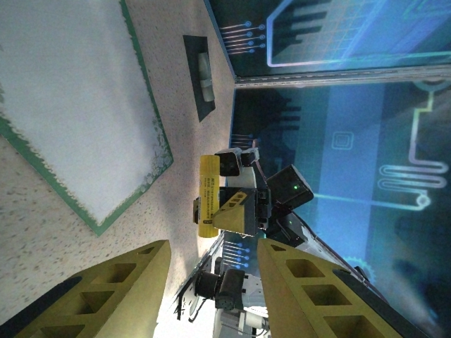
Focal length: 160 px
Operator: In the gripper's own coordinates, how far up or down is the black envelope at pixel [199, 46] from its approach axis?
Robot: up 19.6 centimetres
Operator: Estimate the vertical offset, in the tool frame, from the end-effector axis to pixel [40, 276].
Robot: down 6.9 centimetres
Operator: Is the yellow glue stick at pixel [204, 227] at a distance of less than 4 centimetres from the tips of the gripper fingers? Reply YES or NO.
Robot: NO
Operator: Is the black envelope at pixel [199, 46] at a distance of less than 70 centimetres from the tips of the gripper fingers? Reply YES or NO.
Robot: YES
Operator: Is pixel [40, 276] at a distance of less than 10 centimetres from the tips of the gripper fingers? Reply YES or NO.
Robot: NO
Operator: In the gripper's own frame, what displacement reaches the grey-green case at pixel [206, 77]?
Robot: left 2.7 centimetres, up 13.1 centimetres and forward 36.9 centimetres
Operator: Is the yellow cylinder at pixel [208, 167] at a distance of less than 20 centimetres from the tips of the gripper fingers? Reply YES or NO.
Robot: YES
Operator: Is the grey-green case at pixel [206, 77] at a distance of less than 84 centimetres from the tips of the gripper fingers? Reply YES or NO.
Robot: YES
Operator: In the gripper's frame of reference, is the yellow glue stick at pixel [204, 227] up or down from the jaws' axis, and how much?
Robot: down 5.8 centimetres
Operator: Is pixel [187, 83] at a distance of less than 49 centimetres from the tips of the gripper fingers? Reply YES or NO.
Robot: YES
